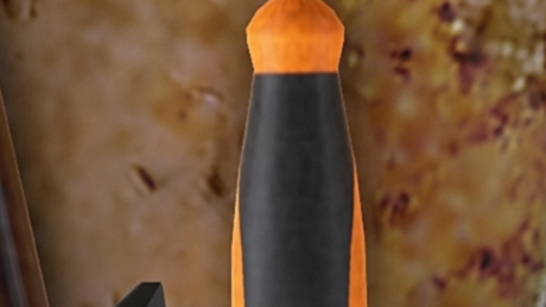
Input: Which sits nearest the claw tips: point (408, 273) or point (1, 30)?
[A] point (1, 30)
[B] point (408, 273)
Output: B
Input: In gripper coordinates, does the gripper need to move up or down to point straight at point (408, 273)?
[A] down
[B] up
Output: A
